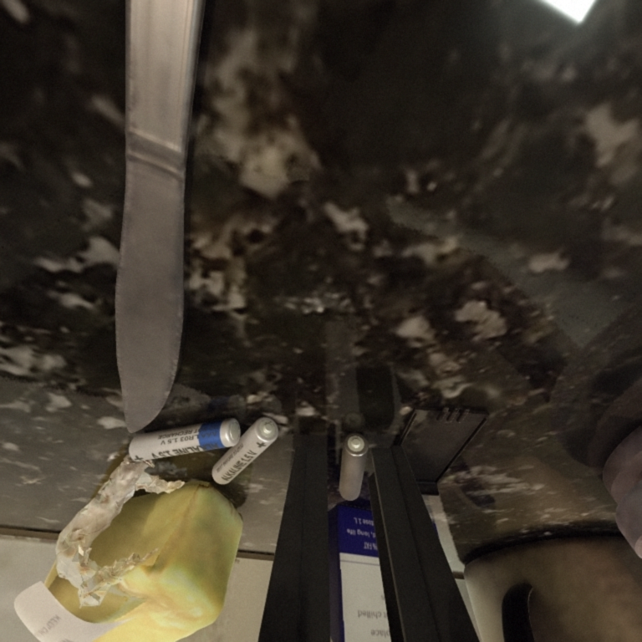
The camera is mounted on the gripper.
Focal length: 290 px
Which way is the black battery cover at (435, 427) from the fingertips, left or right, and how far? Tell me briefly.
Answer:
Around 3.5 centimetres to the right.
Give me the side offset to the point at (13, 478), measured from the fingertips. Tell me briefly.
Answer:
Roughly 16.8 centimetres to the left.
sideways offset the point at (538, 543) vs gripper
Tell me briefly.
Answer:
It's 13.7 centimetres to the right.
Is the gap between the fingertips and the point at (481, 514) smaller than 20 centimetres? Reply YES or NO.
Answer:
YES
What vertical offset, in the gripper frame, lies between the black battery cover and the gripper's approach axis? Tell me briefly.
Answer:
Just 1.6 centimetres up.
wrist camera vertical offset from the gripper's centerline to the point at (13, 478)
Tell me briefly.
Answer:
Go 3.2 centimetres down.
